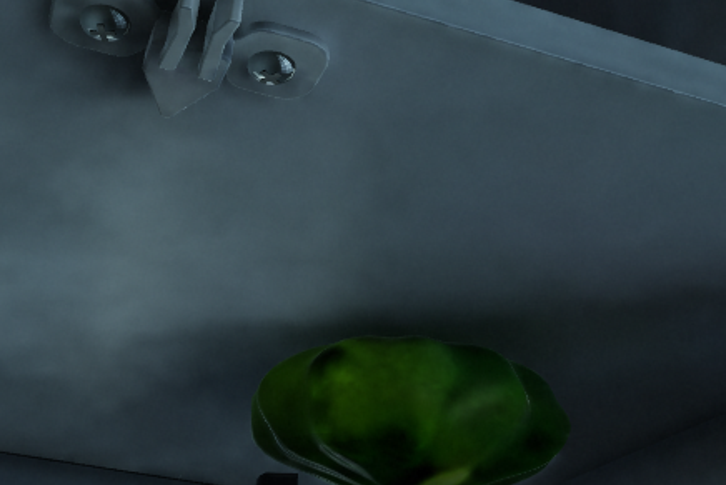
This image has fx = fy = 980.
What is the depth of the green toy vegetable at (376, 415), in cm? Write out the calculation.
Physical size ~ 7.4 cm
Edge pixels: (251, 415), (567, 415)
Size in the image = 567 - 251 = 316 px
Distance = focal length * physical size / size in the image = 980 * 7.4 / 316 = 22.9 cm
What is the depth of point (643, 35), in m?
0.359
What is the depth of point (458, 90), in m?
0.157
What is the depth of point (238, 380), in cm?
27.4
